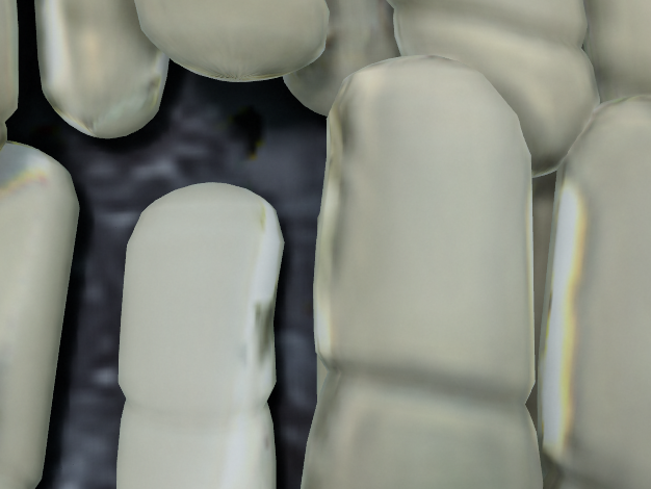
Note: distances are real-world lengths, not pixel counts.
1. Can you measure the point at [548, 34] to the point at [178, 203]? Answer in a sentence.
Measured point to point, the point at [548, 34] and the point at [178, 203] are 4.6 centimeters apart.
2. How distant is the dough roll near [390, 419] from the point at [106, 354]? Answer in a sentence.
A straight line from the point at [106, 354] to the dough roll near [390, 419] would be 5.0 centimeters long.
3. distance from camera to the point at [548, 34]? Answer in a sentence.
Looking through the camera, the point at [548, 34] is about 13.2 centimeters away.
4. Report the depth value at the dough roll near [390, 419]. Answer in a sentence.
From the viewpoint of this photo, the dough roll near [390, 419] is 12.2 centimeters away.
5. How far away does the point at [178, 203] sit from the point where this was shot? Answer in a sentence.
From the viewpoint of this photo, the point at [178, 203] is 14.8 centimeters away.
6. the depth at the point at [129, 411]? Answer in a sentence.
Measured from the camera, the point at [129, 411] is 14.7 centimeters away.
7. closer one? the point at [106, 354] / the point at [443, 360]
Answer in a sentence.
Between the point at [106, 354] and the point at [443, 360], the lens is nearest to the point at [443, 360].
